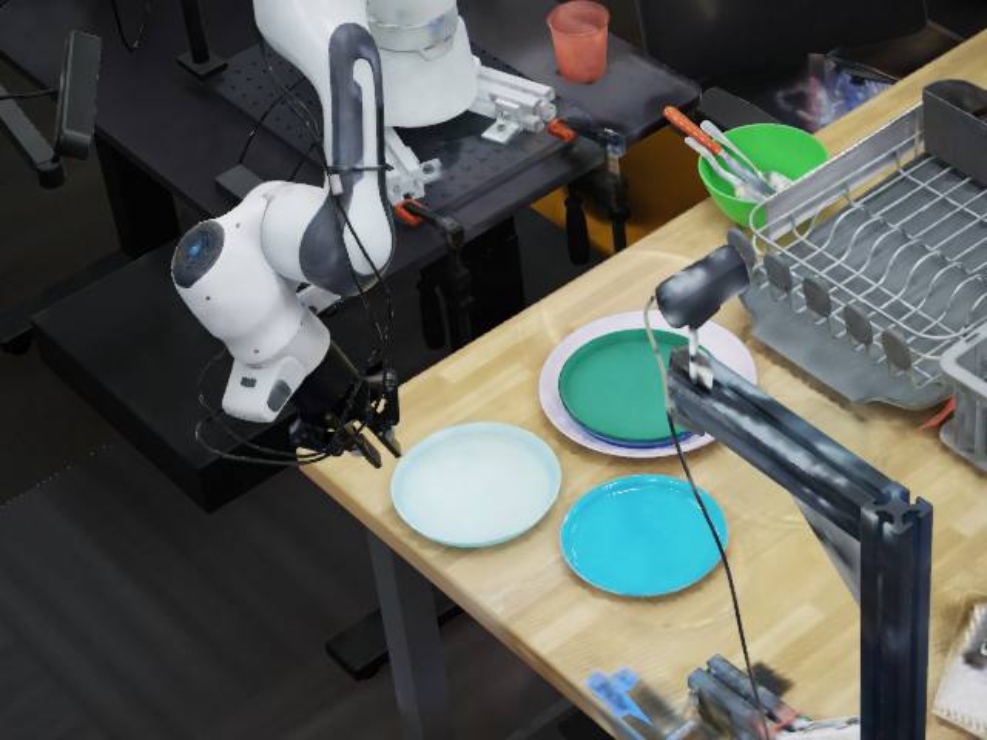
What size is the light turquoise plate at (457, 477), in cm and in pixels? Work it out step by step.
Real size ~ 18.4 cm
Opposite edges: (391, 484), (559, 484)
Size in the image = 559 - 391 = 168 px
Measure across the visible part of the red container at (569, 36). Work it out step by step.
Real size ~ 6.6 cm
Opposite edges: (554, 40), (606, 40)
Size in the image = 606 - 554 = 52 px
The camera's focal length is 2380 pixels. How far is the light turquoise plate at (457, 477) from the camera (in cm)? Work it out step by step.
Depth = focal length * real size / size in the image = 2380 * 18.4 / 168 = 260.7 cm
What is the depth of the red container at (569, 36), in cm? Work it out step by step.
Depth = focal length * real size / size in the image = 2380 * 6.6 / 52 = 302.1 cm
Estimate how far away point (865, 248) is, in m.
2.80
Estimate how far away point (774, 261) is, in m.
2.64
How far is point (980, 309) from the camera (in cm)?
270.0
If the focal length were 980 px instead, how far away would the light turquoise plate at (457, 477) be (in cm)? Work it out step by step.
Depth = focal length * real size / size in the image = 980 * 18.4 / 168 = 107.3 cm
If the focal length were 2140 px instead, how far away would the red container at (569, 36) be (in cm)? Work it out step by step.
Depth = focal length * real size / size in the image = 2140 * 6.6 / 52 = 271.6 cm
